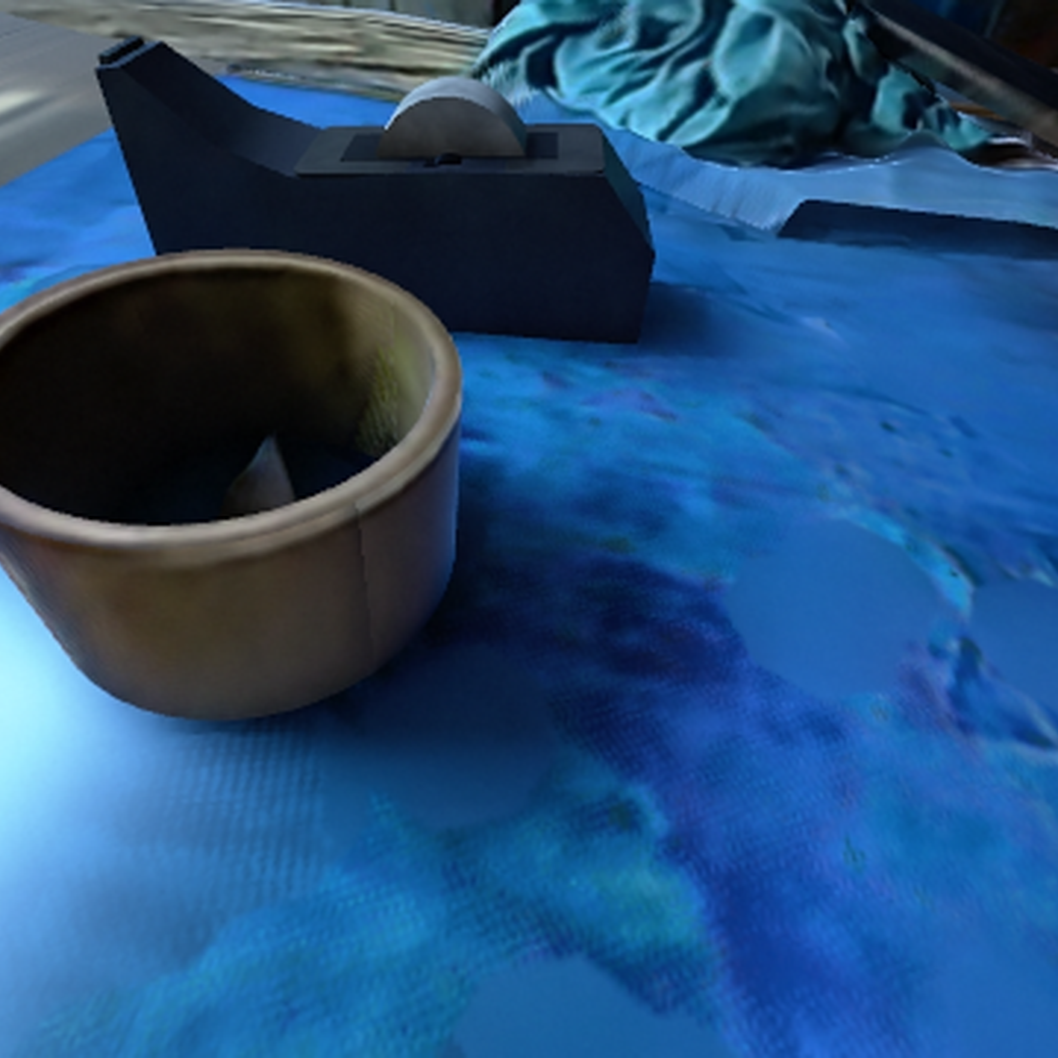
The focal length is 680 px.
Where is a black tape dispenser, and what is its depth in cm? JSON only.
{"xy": [498, 251], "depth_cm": 19.8}
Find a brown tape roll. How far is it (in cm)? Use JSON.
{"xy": [301, 636], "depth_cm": 11.0}
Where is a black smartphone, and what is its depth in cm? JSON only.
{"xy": [1003, 77], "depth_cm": 32.0}
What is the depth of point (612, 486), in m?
0.171
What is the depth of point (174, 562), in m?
0.089
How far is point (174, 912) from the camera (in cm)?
10.2
